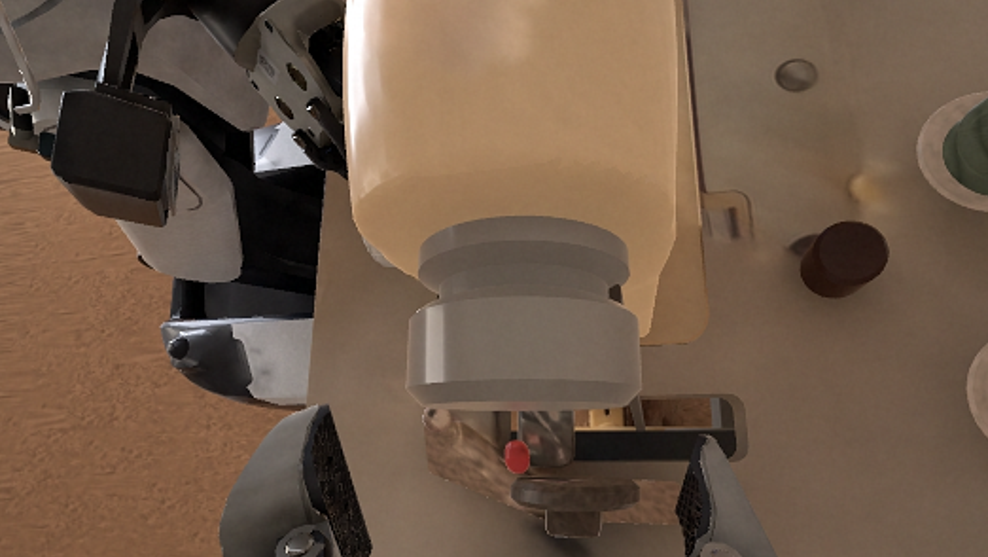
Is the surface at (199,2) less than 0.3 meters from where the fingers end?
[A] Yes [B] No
A
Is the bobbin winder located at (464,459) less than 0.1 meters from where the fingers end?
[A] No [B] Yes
A
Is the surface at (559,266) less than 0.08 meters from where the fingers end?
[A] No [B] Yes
B
